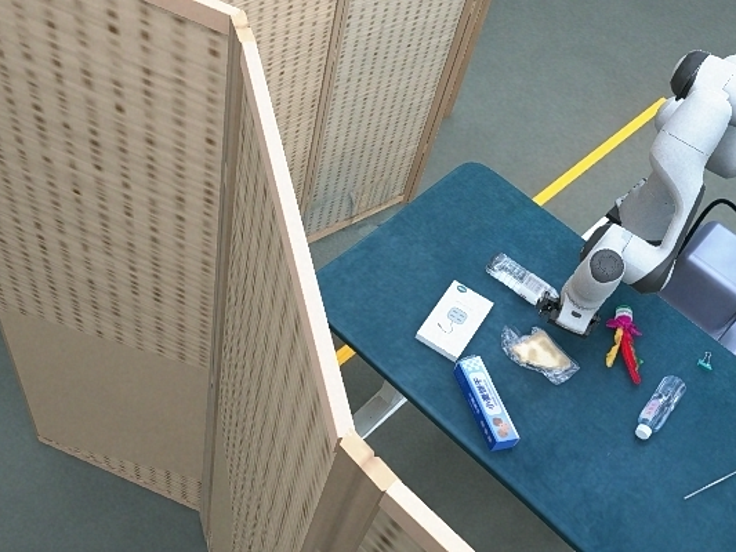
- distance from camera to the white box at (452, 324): 2.00 metres
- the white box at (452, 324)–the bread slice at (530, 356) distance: 0.20 metres
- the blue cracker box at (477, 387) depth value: 1.88 metres
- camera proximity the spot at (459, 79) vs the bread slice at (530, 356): the bread slice at (530, 356)
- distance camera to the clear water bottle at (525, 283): 2.07 metres
